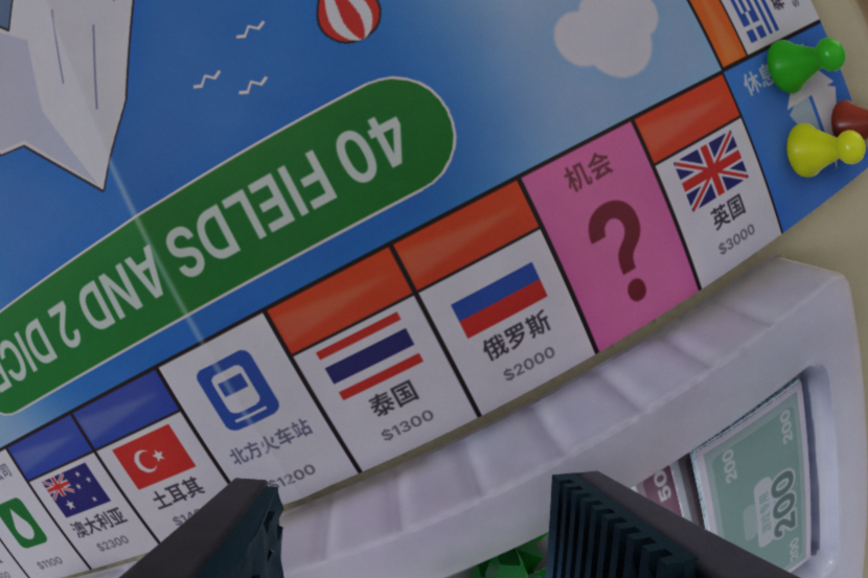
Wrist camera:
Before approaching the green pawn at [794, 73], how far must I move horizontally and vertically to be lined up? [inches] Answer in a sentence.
The move is 4.5 in to the right and 4.2 in up.
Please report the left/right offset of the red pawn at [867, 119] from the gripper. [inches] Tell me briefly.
Probably 5.7 in to the right.
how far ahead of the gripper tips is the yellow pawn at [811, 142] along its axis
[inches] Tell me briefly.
1.0 in.
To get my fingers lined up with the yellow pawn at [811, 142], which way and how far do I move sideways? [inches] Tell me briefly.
Something like 4.8 in to the right.
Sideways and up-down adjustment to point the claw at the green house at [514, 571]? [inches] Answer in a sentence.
You'd go 1.2 in to the right and 1.2 in down.
